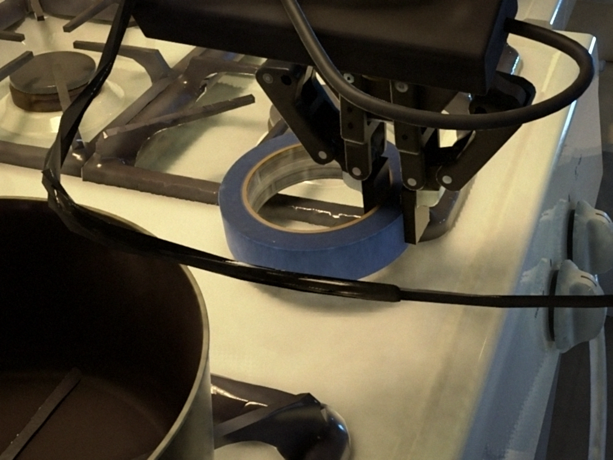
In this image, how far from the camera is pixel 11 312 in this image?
0.397 m

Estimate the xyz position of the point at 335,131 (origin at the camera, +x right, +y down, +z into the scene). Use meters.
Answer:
(0.015, -0.050, 0.465)

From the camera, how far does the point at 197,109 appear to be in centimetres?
60.2

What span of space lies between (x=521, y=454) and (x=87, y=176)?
12.22 inches

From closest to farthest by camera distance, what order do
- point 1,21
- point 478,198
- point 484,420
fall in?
1. point 484,420
2. point 478,198
3. point 1,21

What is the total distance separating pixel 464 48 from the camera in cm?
28.4

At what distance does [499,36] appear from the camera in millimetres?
296

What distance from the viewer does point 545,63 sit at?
2.302ft

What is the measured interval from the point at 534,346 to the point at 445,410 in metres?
0.138

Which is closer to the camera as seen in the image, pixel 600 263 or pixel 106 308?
pixel 106 308

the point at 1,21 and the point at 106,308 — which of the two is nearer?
the point at 106,308

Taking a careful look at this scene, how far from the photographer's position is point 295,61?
1.055ft

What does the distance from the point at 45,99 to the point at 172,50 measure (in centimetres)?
14.1

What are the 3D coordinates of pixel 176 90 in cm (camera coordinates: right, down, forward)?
(-9.4, -10.1, 66.4)

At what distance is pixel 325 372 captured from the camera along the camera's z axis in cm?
43.7

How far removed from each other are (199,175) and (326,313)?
0.208 meters

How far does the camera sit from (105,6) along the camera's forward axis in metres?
0.769
